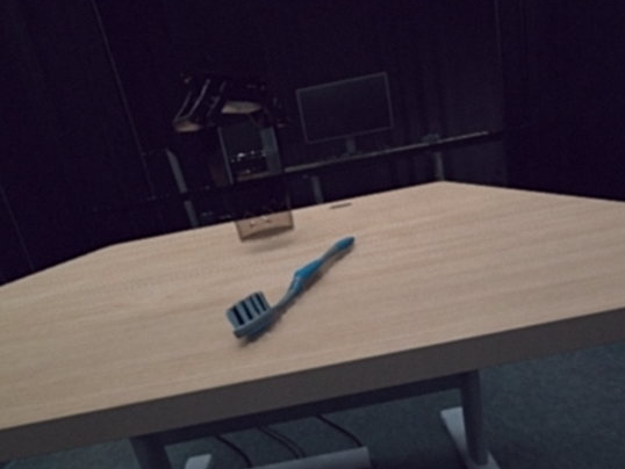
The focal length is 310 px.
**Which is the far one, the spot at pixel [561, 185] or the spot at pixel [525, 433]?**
the spot at pixel [561, 185]

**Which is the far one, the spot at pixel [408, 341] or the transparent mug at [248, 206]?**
the transparent mug at [248, 206]

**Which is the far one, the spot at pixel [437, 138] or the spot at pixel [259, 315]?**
the spot at pixel [437, 138]

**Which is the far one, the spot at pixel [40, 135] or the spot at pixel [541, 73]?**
the spot at pixel [40, 135]

